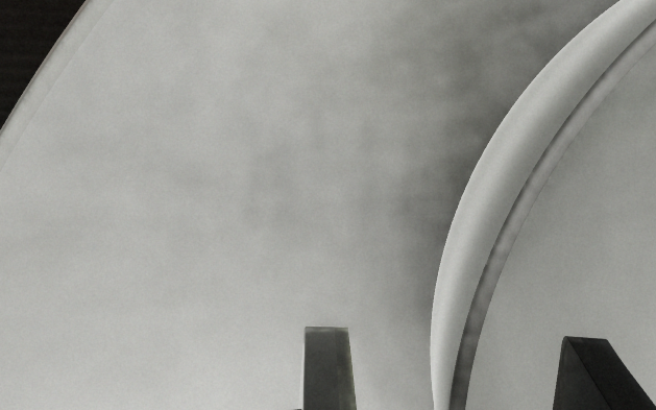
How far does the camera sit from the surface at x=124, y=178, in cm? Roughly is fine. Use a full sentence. Looking through the camera, the surface at x=124, y=178 is about 20 cm away.
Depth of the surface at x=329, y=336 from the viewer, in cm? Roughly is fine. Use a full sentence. From the viewpoint of this photo, the surface at x=329, y=336 is 16 cm away.
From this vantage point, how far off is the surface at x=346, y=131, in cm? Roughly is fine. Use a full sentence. From where the picture was taken, the surface at x=346, y=131 is about 21 cm away.
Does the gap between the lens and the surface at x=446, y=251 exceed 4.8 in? yes
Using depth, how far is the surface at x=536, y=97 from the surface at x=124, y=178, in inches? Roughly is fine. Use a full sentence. The vector from the surface at x=536, y=97 to the surface at x=124, y=178 has a length of 3 in.
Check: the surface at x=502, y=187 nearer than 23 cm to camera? yes
